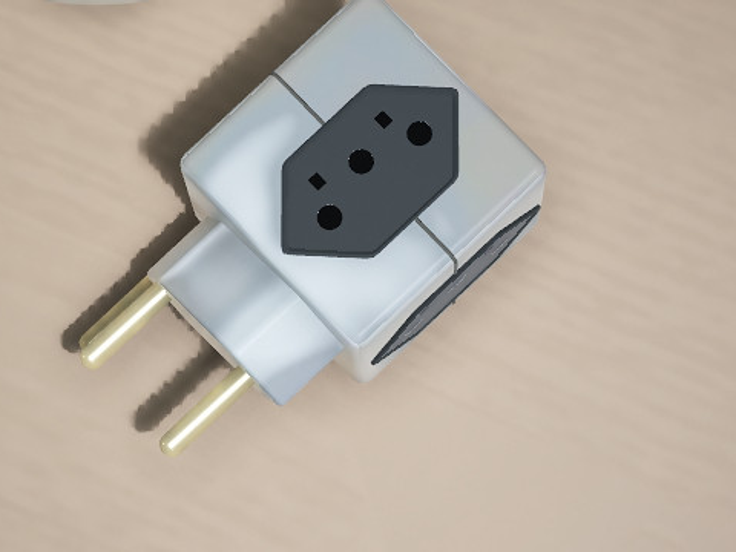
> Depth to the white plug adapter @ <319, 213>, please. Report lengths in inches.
about 22 in
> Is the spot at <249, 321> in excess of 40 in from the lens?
no
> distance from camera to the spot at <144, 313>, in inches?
about 23 in
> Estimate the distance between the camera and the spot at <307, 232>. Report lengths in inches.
about 22 in
